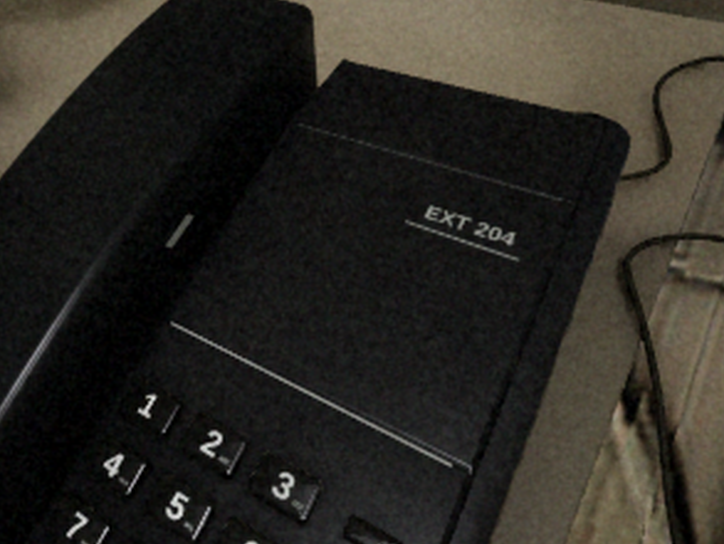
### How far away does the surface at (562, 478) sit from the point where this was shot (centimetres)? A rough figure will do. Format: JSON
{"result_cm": 18}

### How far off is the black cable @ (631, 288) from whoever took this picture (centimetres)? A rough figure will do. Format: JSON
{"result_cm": 20}

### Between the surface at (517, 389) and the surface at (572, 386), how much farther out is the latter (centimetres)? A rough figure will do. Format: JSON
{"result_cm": 5}

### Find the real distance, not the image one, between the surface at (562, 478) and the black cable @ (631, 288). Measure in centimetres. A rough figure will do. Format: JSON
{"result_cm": 6}

